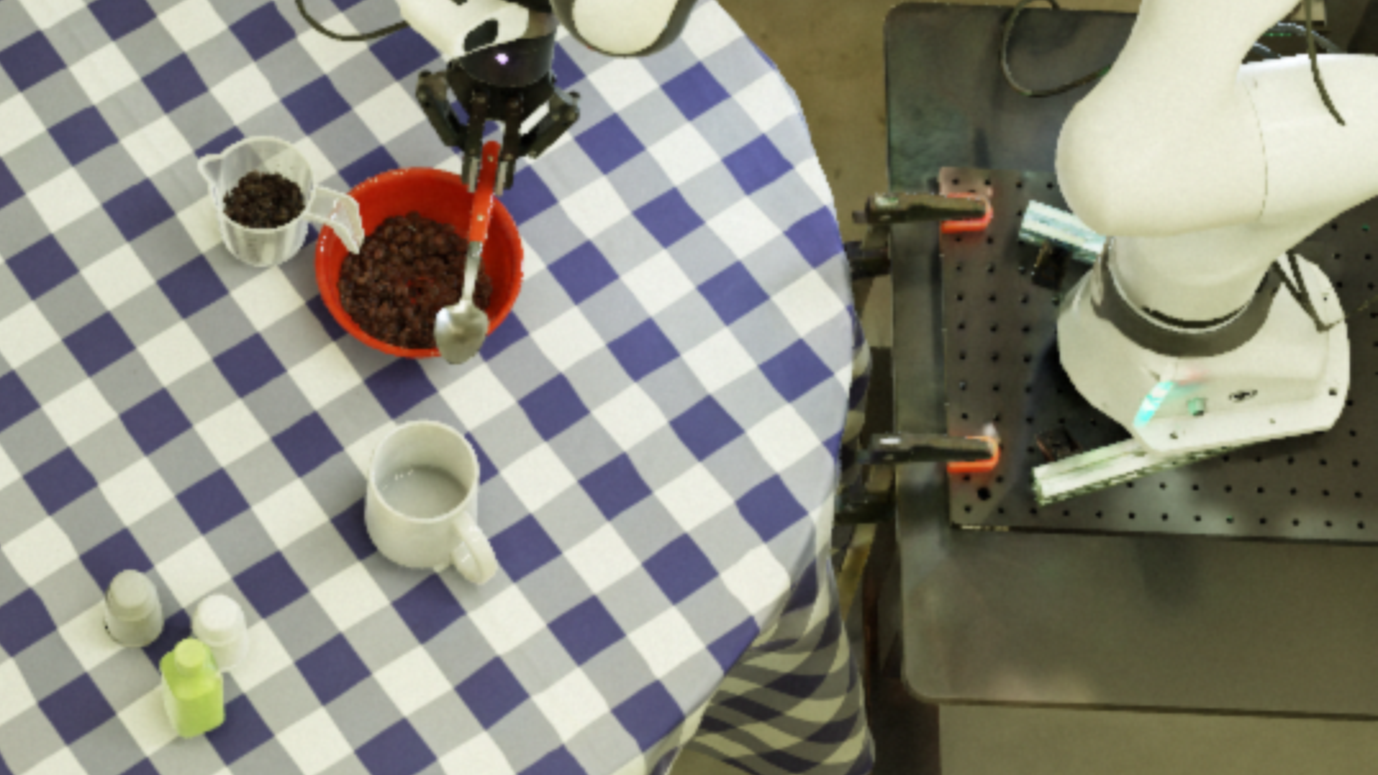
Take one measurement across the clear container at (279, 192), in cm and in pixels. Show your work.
Real span ≈ 9.6 cm
Opposite edges: (260, 136), (299, 248)
Span in pixels = √((299 - 260)² + (248 - 136)²) = 119 px
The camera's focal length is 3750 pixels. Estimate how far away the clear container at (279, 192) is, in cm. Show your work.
Depth = focal length × real span / span in pixels = 3750 × 9.6 / 119 = 302.5 cm
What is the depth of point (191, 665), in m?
2.699
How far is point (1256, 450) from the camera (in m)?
2.906
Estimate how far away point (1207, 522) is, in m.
2.875
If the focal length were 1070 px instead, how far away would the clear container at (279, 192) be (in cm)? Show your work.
Depth = focal length × real span / span in pixels = 1070 × 9.6 / 119 = 86.3 cm
